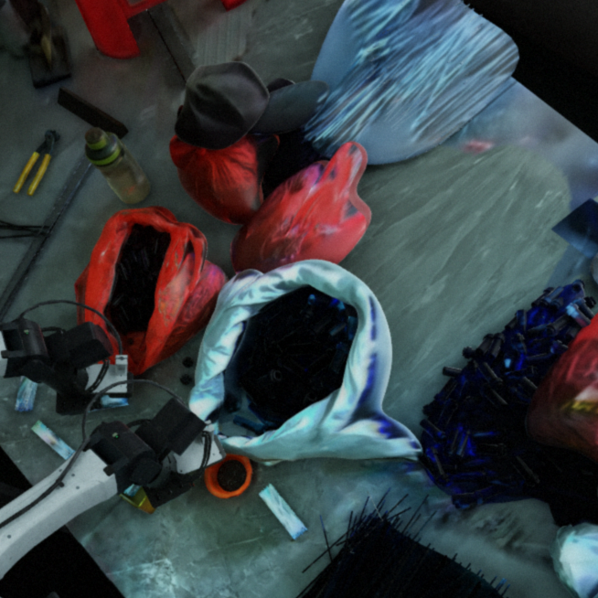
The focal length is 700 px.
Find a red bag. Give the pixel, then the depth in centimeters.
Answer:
(308, 201), 133.9 centimeters

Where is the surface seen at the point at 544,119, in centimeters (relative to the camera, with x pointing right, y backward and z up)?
(49.8, -143.5, 36.2)

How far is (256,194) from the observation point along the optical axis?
142.9cm

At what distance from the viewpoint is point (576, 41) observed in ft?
7.798

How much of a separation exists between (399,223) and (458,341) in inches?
10.97

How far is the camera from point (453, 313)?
128.0cm

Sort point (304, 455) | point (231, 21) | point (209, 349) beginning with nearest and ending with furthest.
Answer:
point (304, 455) < point (209, 349) < point (231, 21)

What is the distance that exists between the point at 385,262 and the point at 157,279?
1.417 feet

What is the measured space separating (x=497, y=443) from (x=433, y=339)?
22.8 centimetres

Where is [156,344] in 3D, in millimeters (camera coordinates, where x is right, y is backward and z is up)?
(-259, -1298, -84)

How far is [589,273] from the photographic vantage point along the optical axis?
1.263m

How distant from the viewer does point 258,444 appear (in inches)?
44.28

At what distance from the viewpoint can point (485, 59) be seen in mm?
1501

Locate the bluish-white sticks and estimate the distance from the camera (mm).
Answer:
[389, 88], 1469 mm

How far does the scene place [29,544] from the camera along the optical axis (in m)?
0.827

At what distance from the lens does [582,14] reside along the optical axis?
2277mm

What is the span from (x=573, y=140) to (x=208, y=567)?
105.9 cm

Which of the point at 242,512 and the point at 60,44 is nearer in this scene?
the point at 242,512

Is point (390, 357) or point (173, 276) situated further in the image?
point (173, 276)
